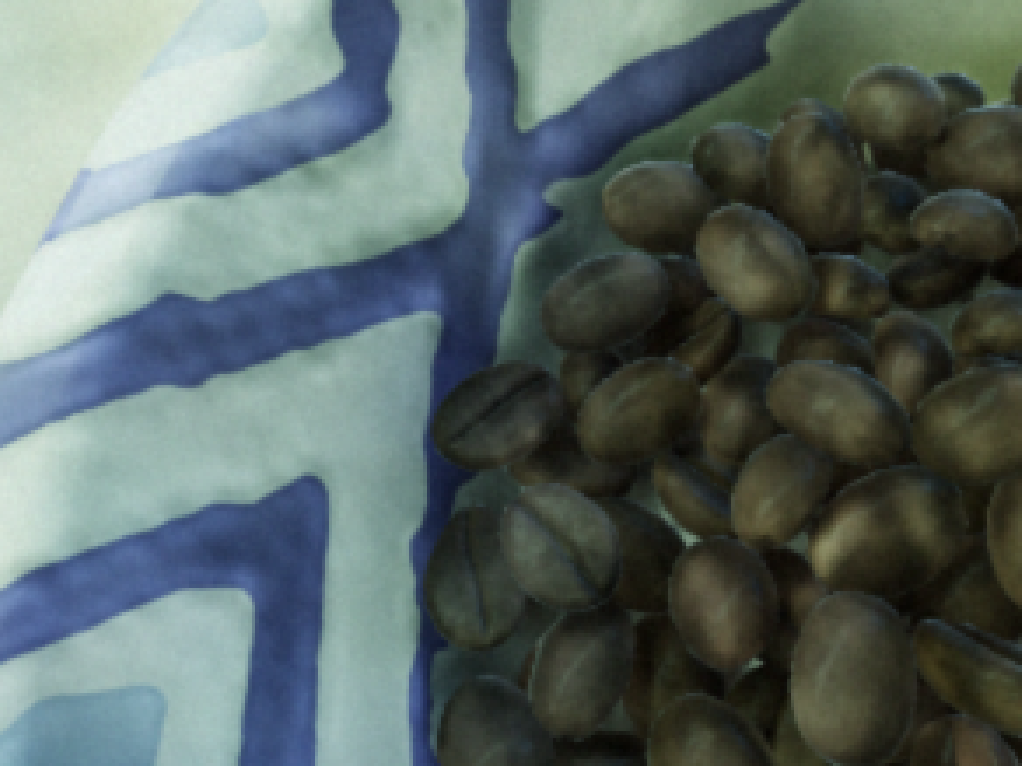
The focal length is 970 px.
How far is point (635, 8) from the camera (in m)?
0.083
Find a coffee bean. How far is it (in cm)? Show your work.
Position in the image: (558, 543)
Opposite edges: (514, 500), (612, 597)
Span in pixels = sqrt((612 - 514)^2 + (597 - 500)^2) = 138 px
Physical span: about 1.0 cm
Distance from the camera = focal length * physical span / span in pixels = 970 * 1.0 / 138 = 7.0 cm
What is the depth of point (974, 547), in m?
0.070
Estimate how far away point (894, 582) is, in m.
0.066
